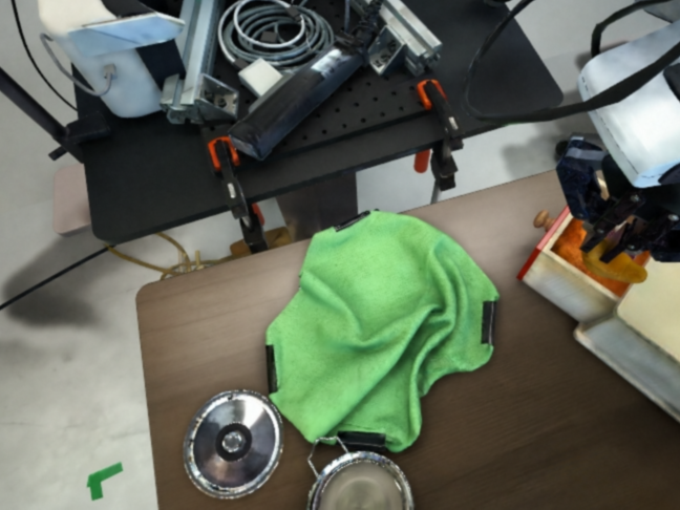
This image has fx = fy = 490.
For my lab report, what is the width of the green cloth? 18.6 centimeters
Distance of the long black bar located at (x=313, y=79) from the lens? 56.7 centimeters
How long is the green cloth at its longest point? 26.4 centimeters
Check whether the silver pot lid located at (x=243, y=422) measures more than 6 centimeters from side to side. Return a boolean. true
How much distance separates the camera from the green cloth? 49.3 centimeters
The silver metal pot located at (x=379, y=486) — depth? 47.5 centimeters
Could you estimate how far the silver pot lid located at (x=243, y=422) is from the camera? 49.1 centimeters
